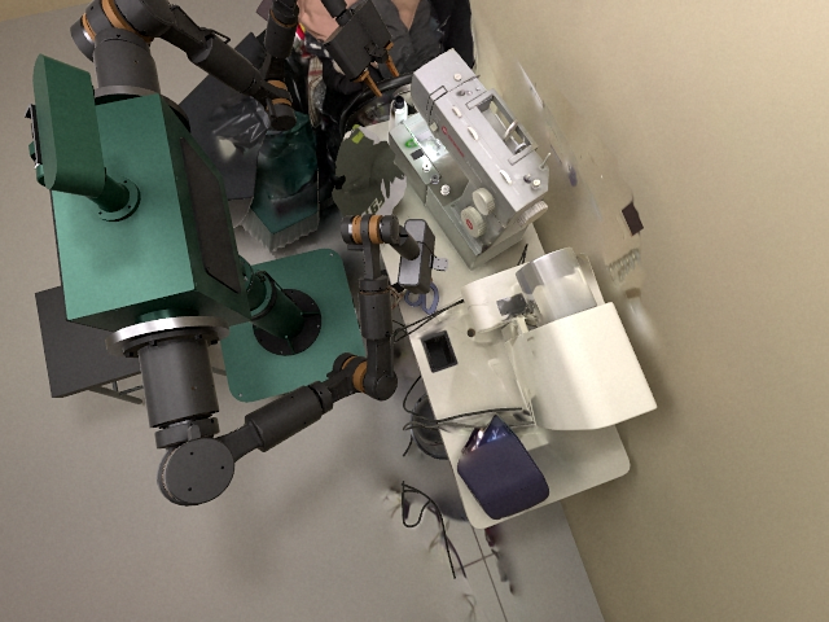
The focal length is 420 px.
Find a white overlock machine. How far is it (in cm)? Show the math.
Pixel: (547, 320)
Opposite edges: (522, 264), (593, 430)
Apparent span = sqrt((593 - 522)**2 + (430 - 264)**2) = 181 px
Physical span ~ 34.0 cm
Distance from the camera = focal length * physical span / apparent span = 420 * 34.0 / 181 = 78.9 cm
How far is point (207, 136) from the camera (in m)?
1.344
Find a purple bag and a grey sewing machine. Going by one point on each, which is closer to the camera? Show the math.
Purple bag: pixel (501, 451), depth ~ 96.2 cm
Grey sewing machine: pixel (461, 134), depth ~ 85.0 cm
Depths: 85.0 < 96.2
Closer: grey sewing machine
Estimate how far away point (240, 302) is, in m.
0.769
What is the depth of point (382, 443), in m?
1.722
